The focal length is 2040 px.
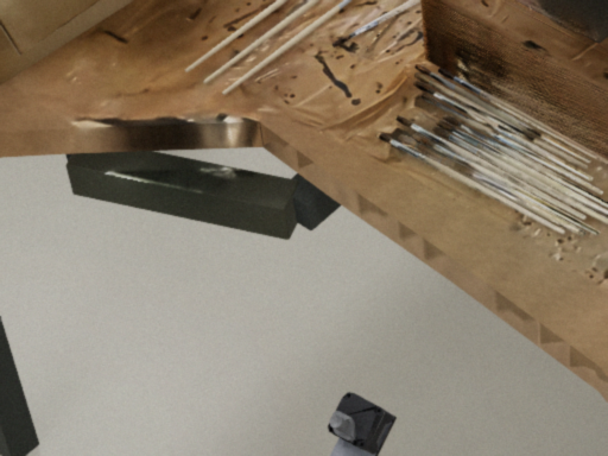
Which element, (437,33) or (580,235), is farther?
(437,33)

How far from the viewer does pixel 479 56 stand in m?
1.600

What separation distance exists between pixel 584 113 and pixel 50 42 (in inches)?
17.94

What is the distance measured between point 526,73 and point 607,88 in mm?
81

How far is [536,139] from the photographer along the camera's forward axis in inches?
61.96

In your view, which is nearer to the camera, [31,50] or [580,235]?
[580,235]

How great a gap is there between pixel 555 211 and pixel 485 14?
171 mm

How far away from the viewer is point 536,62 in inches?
61.06

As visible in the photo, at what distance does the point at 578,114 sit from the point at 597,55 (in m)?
0.048

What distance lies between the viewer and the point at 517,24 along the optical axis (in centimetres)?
156.8

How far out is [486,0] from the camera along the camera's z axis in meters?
1.591

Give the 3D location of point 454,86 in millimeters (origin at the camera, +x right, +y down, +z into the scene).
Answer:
(120, -113, 1625)

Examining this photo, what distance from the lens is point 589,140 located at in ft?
5.119

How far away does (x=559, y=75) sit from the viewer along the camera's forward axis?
1.539 m

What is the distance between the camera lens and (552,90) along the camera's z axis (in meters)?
1.557

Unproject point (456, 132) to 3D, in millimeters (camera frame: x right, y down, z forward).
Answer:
(119, -74, 1588)

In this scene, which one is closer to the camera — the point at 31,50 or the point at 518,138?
the point at 518,138
